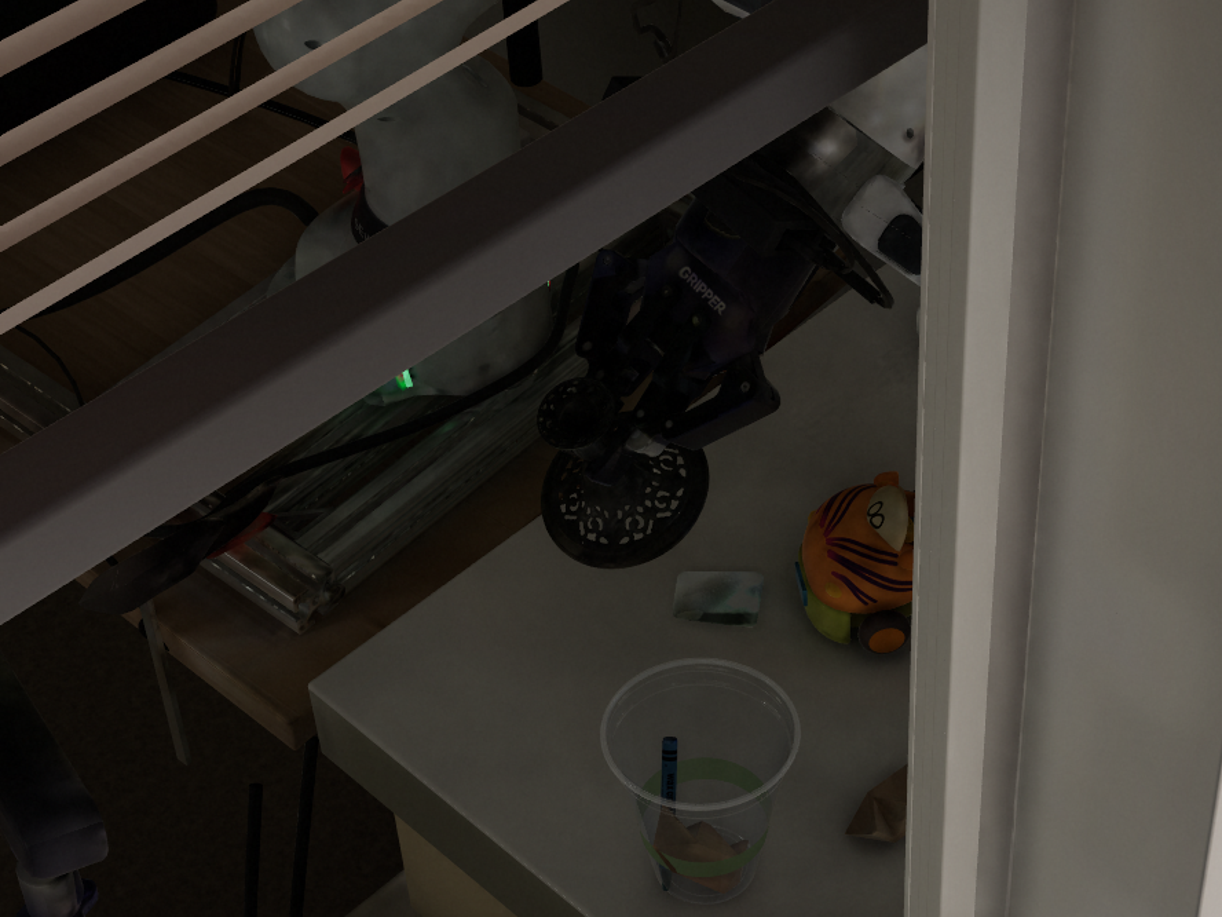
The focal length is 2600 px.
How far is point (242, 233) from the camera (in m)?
2.080
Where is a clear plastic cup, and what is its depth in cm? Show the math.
Position in the image: (717, 709)
Opposite edges: (653, 867), (725, 659)
Span in the image = √((725 - 653)² + (867 - 659)²) = 220 px
Physical span ≈ 11.3 cm
Distance = focal length · physical span / span in the image = 2600 · 11.3 / 220 = 133.5 cm
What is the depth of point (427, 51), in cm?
164.2
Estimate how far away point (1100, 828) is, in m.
0.915
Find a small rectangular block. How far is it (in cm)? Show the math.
Position in the image: (724, 588)
Opposite edges: (675, 590), (760, 601)
Span in the image = √((760 - 675)² + (601 - 590)²) = 86 px
Physical span ≈ 4.9 cm
Distance = focal length · physical span / span in the image = 2600 · 4.9 / 86 = 148.1 cm
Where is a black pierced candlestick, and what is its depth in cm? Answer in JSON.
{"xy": [591, 439], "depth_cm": 133.3}
